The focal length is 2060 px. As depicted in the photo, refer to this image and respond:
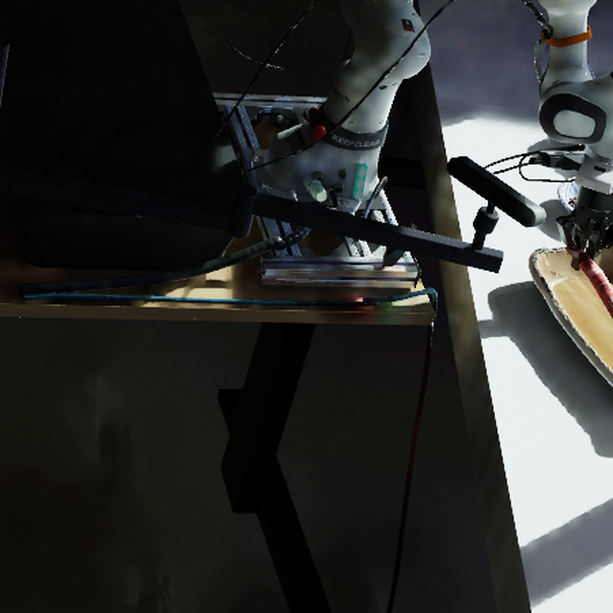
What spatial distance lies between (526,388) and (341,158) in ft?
1.703

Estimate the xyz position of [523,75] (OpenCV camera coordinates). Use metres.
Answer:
(0.442, -0.470, 4.178)

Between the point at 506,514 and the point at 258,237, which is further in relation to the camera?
the point at 258,237

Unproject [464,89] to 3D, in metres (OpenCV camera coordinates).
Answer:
(0.313, -0.432, 4.087)

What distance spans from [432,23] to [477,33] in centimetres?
9.6

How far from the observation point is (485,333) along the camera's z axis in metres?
3.480

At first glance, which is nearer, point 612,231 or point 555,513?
point 555,513

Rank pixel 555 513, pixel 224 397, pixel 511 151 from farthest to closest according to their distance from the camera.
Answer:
pixel 224 397, pixel 511 151, pixel 555 513

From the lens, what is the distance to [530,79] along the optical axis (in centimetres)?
417.2

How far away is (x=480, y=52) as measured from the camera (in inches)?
165.91

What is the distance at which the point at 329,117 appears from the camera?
354.0 centimetres

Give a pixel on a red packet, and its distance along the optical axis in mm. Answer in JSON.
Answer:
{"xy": [600, 282], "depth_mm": 3510}

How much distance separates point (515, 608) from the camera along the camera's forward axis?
3.062 m

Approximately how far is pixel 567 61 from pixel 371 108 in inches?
13.41

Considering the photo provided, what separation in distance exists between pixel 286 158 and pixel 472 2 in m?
0.985

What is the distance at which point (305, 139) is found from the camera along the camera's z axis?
3562 mm

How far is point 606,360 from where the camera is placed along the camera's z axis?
3.463 m

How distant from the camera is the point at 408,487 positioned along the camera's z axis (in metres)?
3.545
